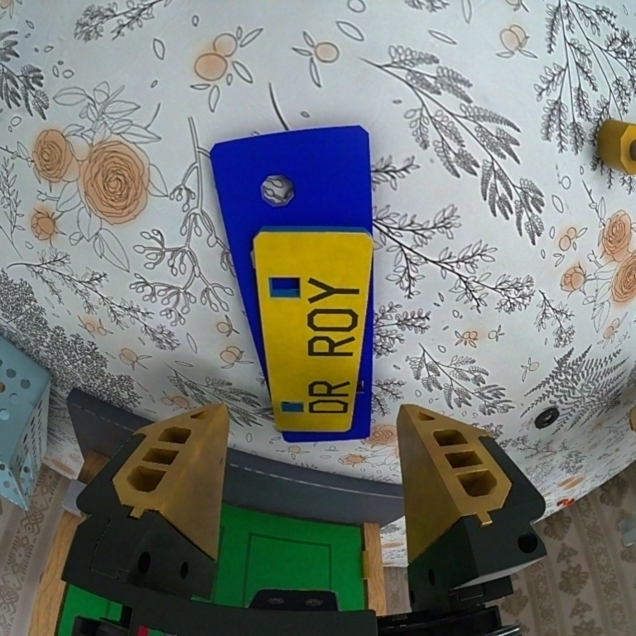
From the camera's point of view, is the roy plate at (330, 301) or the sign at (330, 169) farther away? the roy plate
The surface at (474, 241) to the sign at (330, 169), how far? 72 mm
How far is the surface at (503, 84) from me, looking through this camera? 89 mm
